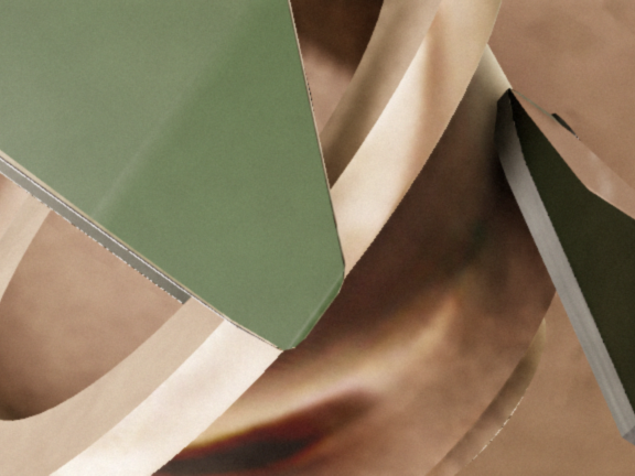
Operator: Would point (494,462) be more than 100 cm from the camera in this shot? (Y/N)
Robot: N
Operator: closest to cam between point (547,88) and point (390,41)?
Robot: Point (390,41) is closer to the camera.
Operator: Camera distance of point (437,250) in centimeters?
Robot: Depth: 38.7 cm.
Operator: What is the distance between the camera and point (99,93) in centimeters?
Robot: Point (99,93) sits about 34.6 cm away.
